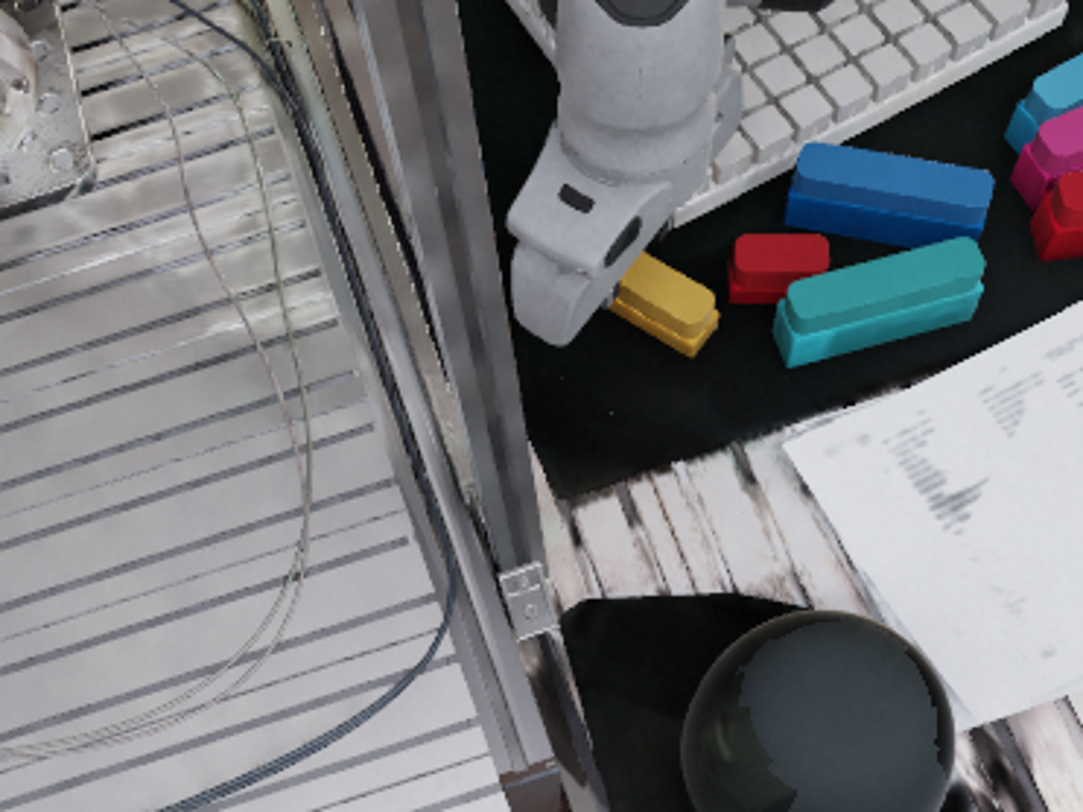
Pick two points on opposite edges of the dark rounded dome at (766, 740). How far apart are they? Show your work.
Real size ≈ 21.1 cm
Edge pixels: (604, 789), (945, 687)
Apparent size = √((945 − 604)² + (789 − 687)²) = 356 px
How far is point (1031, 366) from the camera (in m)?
0.985
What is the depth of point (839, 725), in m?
0.789
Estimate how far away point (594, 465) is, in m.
0.998
